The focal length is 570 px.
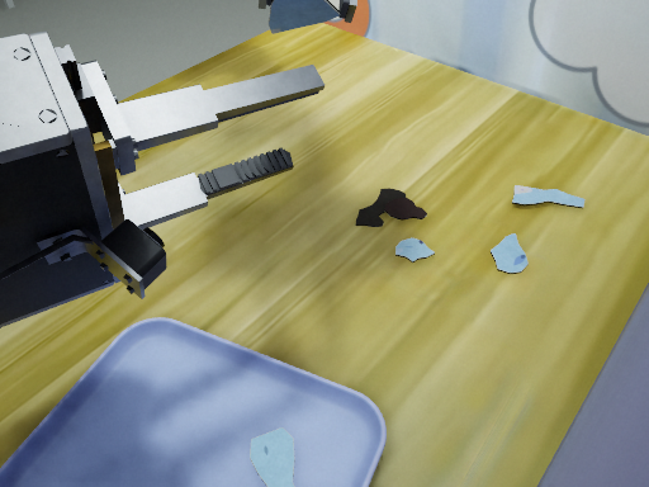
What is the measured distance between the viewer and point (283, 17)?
0.283 meters

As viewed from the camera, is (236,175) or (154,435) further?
(154,435)

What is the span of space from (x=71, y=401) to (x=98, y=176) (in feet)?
0.785

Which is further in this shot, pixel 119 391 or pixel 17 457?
pixel 119 391

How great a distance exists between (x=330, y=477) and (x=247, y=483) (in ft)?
0.169

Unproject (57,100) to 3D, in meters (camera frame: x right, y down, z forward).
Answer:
(-0.088, -0.047, 0.188)

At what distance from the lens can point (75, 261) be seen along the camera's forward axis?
275mm

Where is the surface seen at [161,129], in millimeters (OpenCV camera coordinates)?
(-67, -46, 234)

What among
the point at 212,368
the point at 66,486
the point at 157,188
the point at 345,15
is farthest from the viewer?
the point at 212,368

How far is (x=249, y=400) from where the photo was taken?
1.312 ft

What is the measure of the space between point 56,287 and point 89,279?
0.017 metres

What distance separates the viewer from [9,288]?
0.267 m

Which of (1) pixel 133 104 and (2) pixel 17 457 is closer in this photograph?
(1) pixel 133 104

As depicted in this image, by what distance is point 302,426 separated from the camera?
1.263 ft

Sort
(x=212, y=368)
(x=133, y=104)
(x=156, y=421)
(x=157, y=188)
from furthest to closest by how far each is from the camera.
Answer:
1. (x=212, y=368)
2. (x=156, y=421)
3. (x=157, y=188)
4. (x=133, y=104)

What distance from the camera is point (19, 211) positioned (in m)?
0.211

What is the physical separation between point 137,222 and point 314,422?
0.600ft

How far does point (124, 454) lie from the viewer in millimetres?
372

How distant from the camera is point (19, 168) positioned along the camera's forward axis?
188 millimetres

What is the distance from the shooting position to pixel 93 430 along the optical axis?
38.4 centimetres

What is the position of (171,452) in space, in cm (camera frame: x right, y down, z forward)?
(-10.0, 13.6, 37.3)

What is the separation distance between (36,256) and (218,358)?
0.212m
